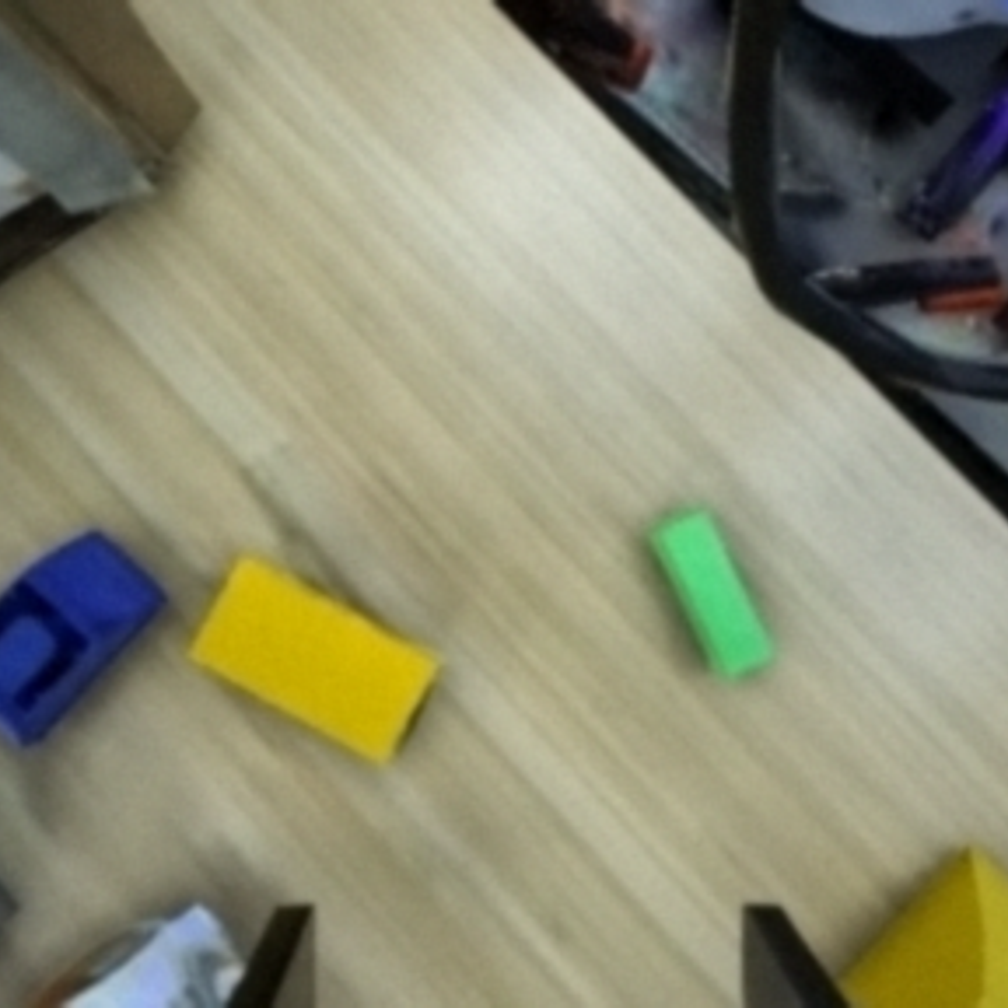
What's the depth of the small green block near [708, 614] in this frame? Answer in mm.
213
I'm about to grab the yellow toy brick near [309, 631]. How wide is it? Answer in mm.
33
How long do you think the yellow toy brick near [309, 631] is? Answer in mm.
63
